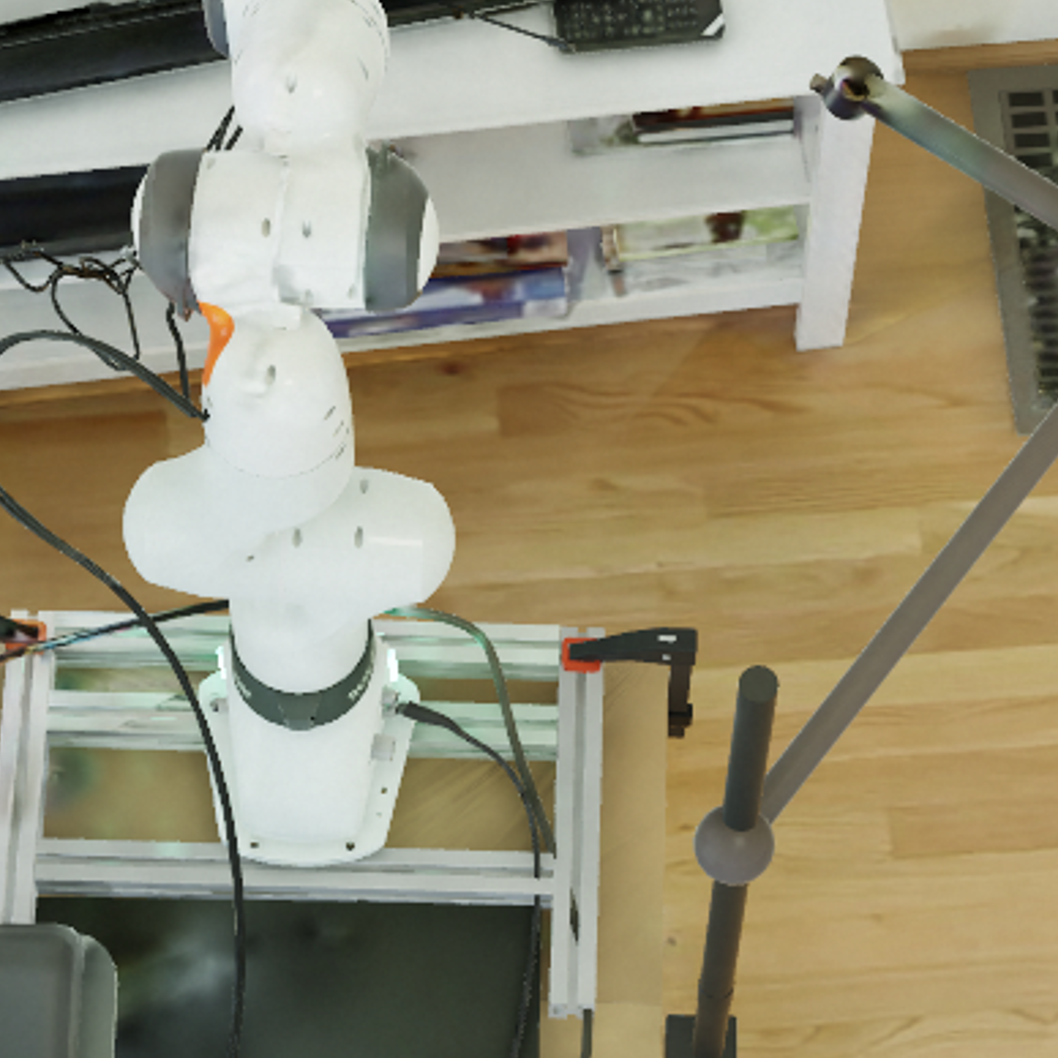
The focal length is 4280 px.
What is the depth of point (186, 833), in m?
3.645
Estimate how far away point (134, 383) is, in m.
4.629
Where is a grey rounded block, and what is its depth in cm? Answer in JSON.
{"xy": [6, 1048], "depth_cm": 332.1}
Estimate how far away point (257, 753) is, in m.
3.540
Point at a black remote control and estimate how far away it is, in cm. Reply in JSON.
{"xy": [628, 28], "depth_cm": 408.0}
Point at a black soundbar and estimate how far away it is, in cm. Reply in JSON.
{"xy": [74, 61], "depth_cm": 399.9}
